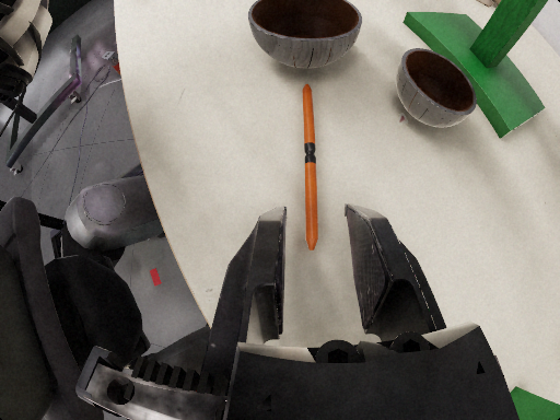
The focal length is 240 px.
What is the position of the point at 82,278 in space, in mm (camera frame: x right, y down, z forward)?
(-190, 66, 170)

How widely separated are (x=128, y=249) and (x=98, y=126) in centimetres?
81.2

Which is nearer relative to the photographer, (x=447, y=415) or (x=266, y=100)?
(x=447, y=415)

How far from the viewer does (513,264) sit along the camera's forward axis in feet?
0.383

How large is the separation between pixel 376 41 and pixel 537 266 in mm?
242

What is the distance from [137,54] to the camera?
178 mm

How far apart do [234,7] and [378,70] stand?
0.541 ft

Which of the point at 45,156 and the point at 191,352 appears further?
the point at 45,156

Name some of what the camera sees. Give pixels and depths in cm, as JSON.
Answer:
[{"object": "small grey bowl", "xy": [443, 82], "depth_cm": 13.0}, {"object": "stand", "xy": [493, 77], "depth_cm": 13.7}, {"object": "orange rod", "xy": [312, 236], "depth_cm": 12.3}]

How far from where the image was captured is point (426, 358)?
2.1 centimetres

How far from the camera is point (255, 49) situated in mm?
165

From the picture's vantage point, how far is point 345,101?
150 mm

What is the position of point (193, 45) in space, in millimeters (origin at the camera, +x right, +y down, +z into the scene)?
(-79, -149, 173)

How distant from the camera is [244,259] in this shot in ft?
0.229

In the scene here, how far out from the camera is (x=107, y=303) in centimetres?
18.4

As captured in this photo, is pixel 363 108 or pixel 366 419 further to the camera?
pixel 363 108

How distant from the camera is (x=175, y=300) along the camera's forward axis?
0.864m

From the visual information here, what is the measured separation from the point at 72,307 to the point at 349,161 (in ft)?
0.845
